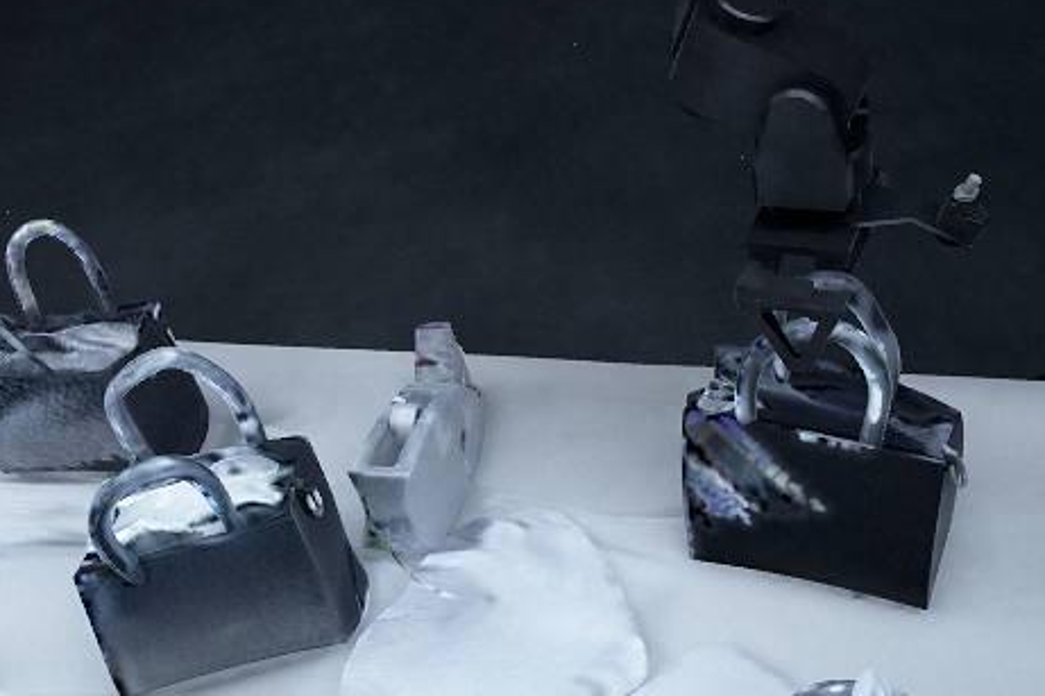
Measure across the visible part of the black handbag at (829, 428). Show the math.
Physical size ~ 20.0 cm
Edges: (687, 398), (961, 457)
Size in the image = sqrt((961 - 687)**2 + (457 - 398)**2) = 280 px
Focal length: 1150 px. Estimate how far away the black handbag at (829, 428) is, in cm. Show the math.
Depth = focal length * physical size / size in the image = 1150 * 20.0 / 280 = 82.1 cm
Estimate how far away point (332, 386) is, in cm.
119.7
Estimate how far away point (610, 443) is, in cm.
105.9
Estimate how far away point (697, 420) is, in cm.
86.0
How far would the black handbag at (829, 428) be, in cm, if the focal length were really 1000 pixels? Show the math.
Depth = focal length * physical size / size in the image = 1000 * 20.0 / 280 = 71.4 cm
